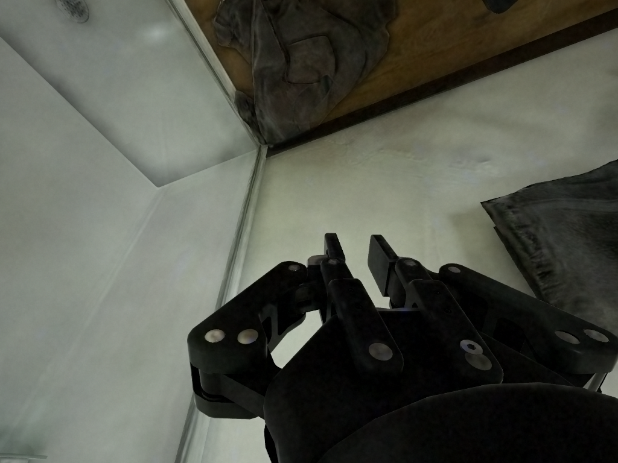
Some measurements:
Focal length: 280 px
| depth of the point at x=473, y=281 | 115 mm. |
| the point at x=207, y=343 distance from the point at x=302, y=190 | 981 mm. |
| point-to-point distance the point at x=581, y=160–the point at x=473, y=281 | 827 mm. |
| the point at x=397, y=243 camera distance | 720 mm. |
